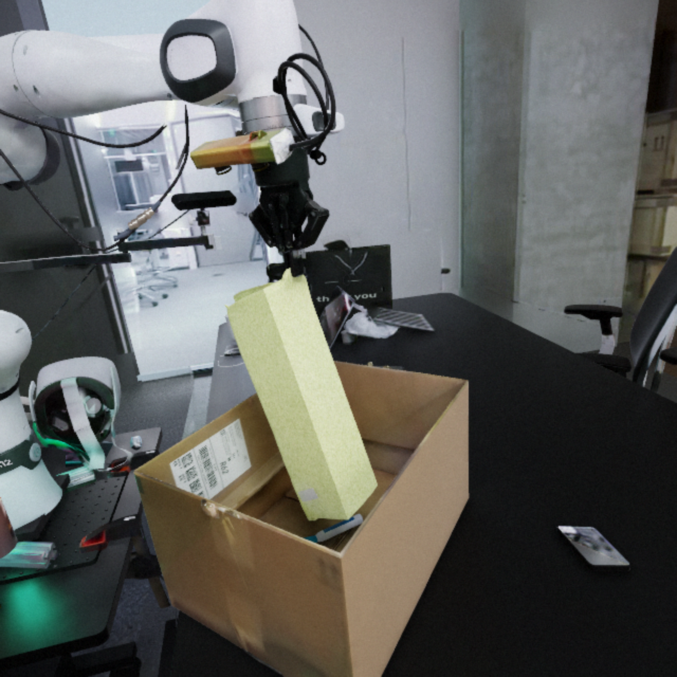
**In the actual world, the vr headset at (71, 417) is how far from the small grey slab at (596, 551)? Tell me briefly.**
The vr headset at (71, 417) and the small grey slab at (596, 551) are 1025 mm apart.

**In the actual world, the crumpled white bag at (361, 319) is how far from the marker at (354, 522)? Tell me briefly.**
The crumpled white bag at (361, 319) and the marker at (354, 522) are 1073 mm apart.

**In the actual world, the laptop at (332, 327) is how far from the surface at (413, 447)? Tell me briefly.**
The laptop at (332, 327) and the surface at (413, 447) are 926 mm apart.

